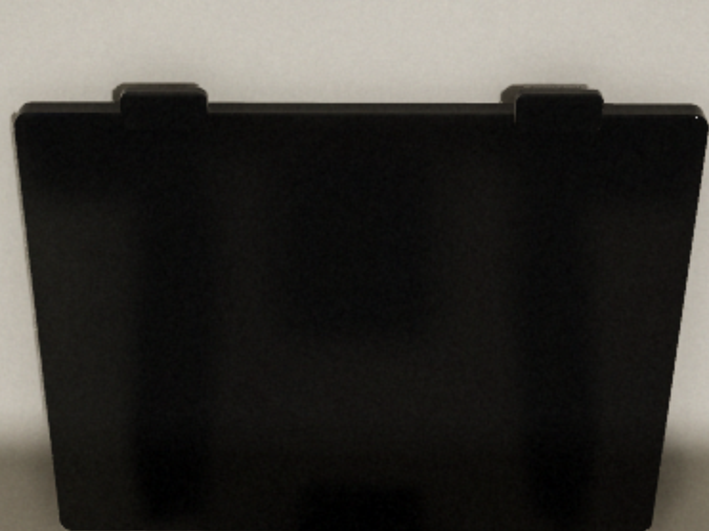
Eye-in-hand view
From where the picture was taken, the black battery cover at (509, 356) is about 15.8 cm away.
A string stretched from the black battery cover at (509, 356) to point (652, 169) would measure 2.3 cm.
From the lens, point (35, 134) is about 14.5 cm away.
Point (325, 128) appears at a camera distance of 14.5 cm.
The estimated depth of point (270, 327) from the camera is 15.6 cm.
